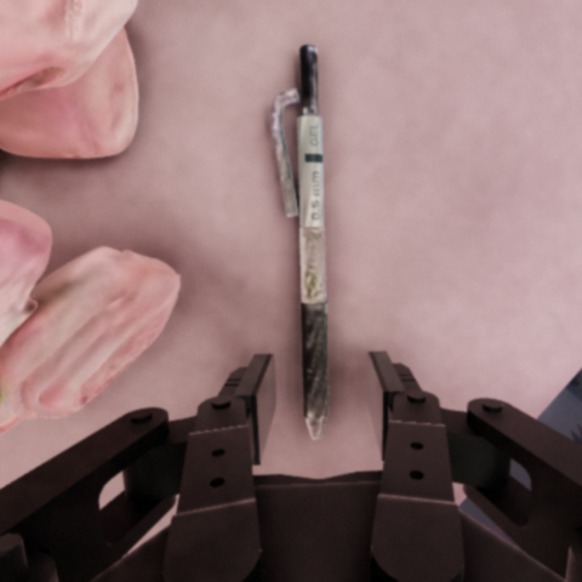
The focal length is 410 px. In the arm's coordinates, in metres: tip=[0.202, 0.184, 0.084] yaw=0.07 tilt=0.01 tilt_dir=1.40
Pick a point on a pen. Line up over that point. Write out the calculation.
Pen: pixel (308, 69)
Where the gripper would land: (321, 375)
Gap right in the image ~ -0.002 m
Gap up in the image ~ 0.107 m
Image right, in the arm's axes = (cos(yaw), sin(yaw)) = (cos(0.07), sin(0.07)) = (0.998, 0.070)
Image up, in the arm's axes = (-sin(yaw), cos(yaw)) = (-0.070, 0.998)
Move = gap right * image right + gap up * image up = -0.002 * (0.998, 0.070) + 0.107 * (-0.070, 0.998) = (-0.009, 0.107) m
Goal = tip + move = (0.202, 0.184) + (-0.009, 0.107) = (0.193, 0.291) m
Length of the move = sqrt((-0.009)**2 + 0.107**2) = 0.107 m
Lined up already (within 0.02 m)? 0.107 >= 0.02, so no
